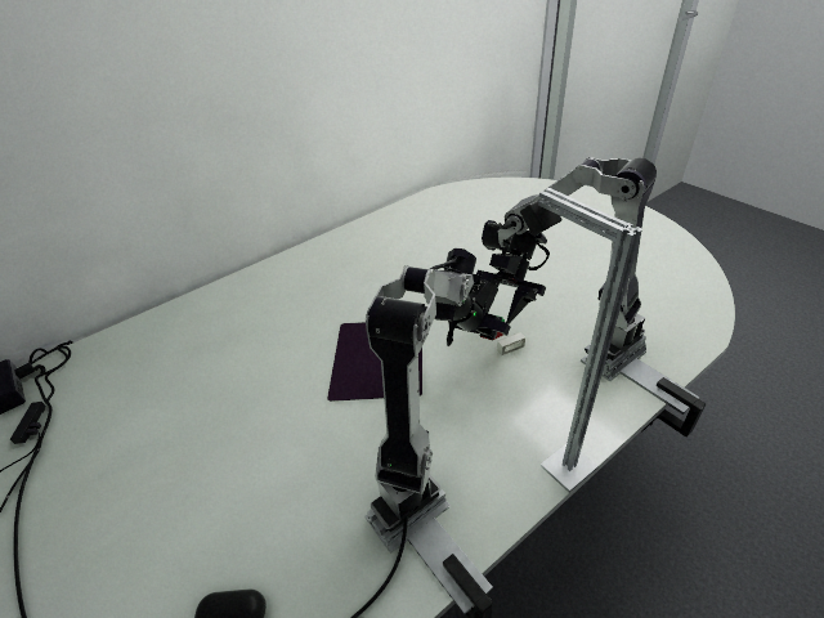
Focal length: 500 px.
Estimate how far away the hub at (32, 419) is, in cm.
108.9
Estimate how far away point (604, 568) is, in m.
1.487
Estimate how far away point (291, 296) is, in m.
1.380
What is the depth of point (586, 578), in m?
1.469
